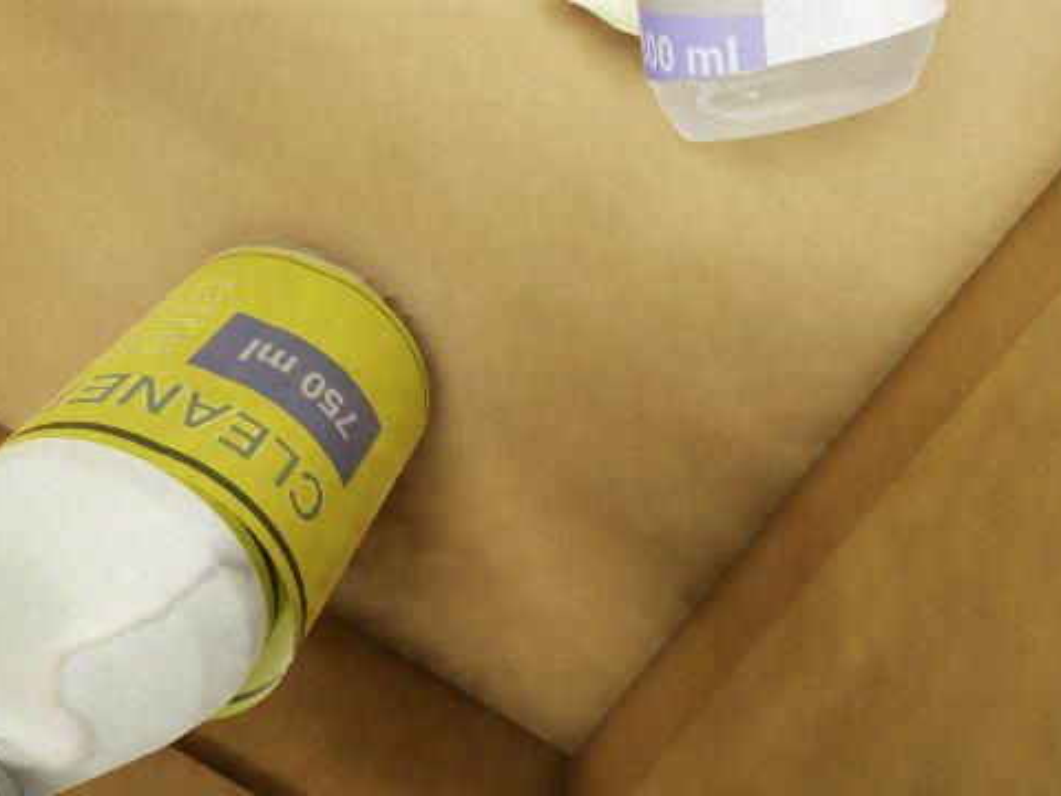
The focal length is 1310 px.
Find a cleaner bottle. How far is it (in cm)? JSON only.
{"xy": [180, 522], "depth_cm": 27.2}
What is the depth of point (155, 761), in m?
0.353
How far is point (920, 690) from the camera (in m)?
0.233
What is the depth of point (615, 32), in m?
0.343
